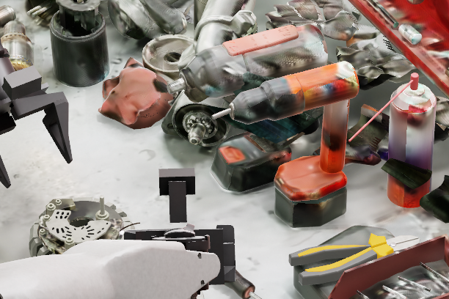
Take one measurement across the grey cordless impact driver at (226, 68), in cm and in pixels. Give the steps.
Physical span ~ 21.3 cm
Endpoints: (167, 87), (324, 38)
Apparent span = sqrt((324 - 167)**2 + (87 - 38)**2) = 164 px
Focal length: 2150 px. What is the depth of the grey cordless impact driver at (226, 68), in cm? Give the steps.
Depth = focal length * physical span / apparent span = 2150 * 21.3 / 164 = 279.2 cm
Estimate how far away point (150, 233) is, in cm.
251.9
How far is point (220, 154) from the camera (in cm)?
284.3
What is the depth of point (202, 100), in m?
2.732
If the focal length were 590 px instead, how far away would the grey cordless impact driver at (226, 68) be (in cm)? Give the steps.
Depth = focal length * physical span / apparent span = 590 * 21.3 / 164 = 76.6 cm
